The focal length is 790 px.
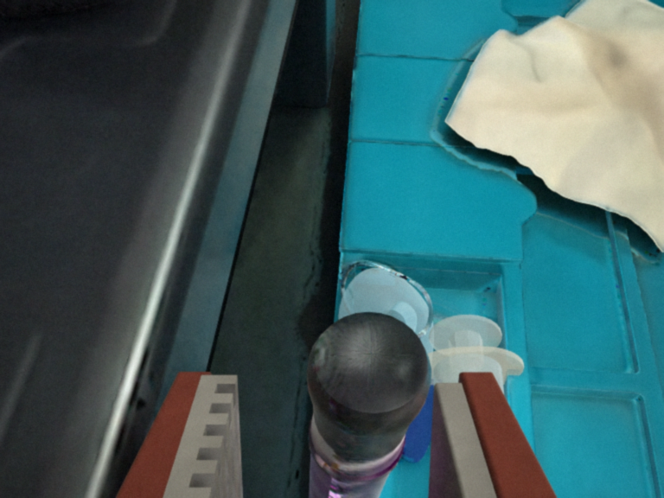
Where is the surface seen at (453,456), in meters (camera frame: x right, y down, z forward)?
(0.012, 0.020, 0.075)

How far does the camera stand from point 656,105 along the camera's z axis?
24.9 centimetres

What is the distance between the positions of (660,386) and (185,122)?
0.15m

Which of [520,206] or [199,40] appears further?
[520,206]

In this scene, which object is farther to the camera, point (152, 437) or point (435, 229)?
point (435, 229)

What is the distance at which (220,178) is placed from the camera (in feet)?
0.40

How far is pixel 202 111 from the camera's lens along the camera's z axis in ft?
0.41

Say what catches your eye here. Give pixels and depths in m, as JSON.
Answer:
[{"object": "purple screwdriver", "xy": [347, 366], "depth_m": 0.067}]

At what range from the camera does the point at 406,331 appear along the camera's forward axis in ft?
0.23

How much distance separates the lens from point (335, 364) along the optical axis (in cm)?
6.7

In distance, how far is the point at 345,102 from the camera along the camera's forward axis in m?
0.28

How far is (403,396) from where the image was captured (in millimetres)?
66

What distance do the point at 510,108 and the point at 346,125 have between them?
0.06m

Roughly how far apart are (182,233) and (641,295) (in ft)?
0.53

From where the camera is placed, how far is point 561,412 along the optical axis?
20.6 centimetres

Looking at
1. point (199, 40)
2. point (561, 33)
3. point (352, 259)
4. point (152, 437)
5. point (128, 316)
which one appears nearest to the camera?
point (152, 437)

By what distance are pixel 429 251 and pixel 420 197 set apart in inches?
0.79

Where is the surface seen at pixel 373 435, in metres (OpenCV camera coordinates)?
(0.004, 0.016, 0.068)
